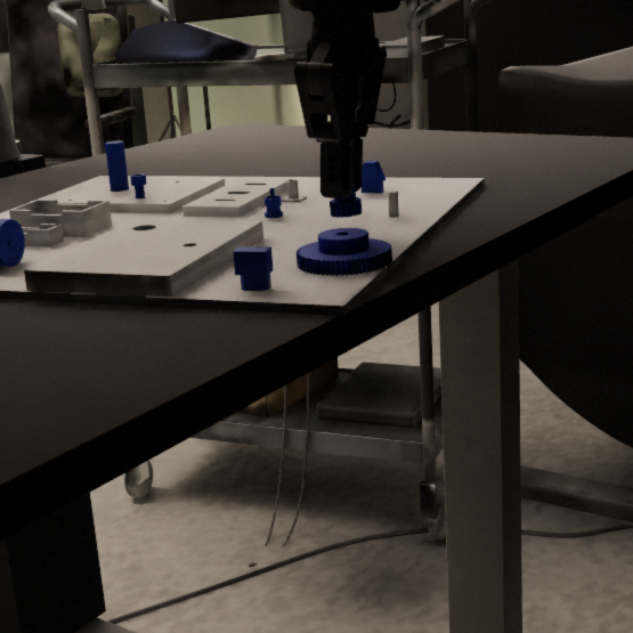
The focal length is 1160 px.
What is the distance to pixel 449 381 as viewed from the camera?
1368 mm

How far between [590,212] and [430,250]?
230 millimetres

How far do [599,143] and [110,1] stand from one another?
1585mm

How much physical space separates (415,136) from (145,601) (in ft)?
4.066

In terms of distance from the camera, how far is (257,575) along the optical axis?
2.264m

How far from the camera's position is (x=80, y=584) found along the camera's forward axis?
1.491m

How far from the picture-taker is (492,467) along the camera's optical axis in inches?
53.83

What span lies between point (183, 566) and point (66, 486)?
6.097 feet

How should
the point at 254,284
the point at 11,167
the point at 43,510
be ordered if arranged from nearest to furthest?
the point at 43,510 < the point at 254,284 < the point at 11,167

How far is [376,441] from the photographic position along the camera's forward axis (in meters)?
2.329

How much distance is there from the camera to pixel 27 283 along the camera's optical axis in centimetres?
74.9

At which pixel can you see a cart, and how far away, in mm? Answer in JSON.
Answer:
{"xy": [294, 428], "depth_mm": 2425}

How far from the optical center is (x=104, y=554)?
2.387 metres

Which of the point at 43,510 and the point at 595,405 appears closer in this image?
the point at 43,510

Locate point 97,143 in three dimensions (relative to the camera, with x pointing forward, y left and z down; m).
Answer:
(2.368, 0.445, -0.352)

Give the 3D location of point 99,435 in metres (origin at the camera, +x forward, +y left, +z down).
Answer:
(0.528, 0.098, 0.054)

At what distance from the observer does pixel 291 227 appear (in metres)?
0.878

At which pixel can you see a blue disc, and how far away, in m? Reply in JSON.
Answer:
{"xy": [314, 257], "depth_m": 0.748}

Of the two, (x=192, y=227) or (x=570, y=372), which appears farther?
(x=570, y=372)
